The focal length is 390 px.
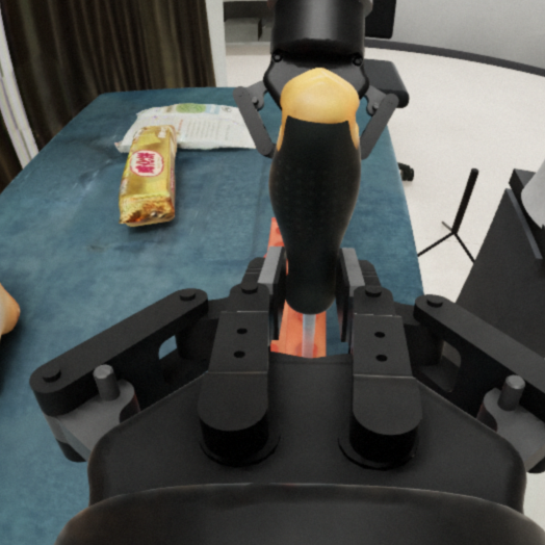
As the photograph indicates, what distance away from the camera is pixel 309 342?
0.639ft

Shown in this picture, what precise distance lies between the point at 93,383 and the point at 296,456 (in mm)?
51

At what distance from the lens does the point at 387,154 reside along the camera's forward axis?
52.4 cm

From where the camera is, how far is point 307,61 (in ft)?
0.888

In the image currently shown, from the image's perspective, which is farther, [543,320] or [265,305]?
[543,320]

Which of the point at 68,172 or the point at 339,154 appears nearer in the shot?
the point at 339,154

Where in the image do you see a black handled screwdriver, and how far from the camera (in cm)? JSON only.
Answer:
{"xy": [328, 134], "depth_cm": 9.8}

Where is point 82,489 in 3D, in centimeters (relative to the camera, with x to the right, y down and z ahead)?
(-14.6, 16.4, 24.3)

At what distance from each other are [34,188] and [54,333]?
28.6 cm

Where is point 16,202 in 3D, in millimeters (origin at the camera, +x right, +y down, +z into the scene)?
(-379, -95, 486)

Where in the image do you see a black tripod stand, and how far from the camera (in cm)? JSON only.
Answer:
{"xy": [468, 188], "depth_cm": 108.8}

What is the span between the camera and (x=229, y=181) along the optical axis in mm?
488

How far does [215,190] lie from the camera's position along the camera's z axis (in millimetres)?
475

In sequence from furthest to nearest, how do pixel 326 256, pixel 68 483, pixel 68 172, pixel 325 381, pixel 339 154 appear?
1. pixel 68 172
2. pixel 68 483
3. pixel 326 256
4. pixel 339 154
5. pixel 325 381

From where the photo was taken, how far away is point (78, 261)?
401 millimetres

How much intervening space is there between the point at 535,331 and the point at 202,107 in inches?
23.88

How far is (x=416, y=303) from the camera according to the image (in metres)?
0.109

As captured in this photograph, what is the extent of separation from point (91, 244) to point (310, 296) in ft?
1.145

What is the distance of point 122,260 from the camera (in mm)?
400

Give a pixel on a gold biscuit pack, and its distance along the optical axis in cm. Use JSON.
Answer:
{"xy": [154, 171], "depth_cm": 42.6}
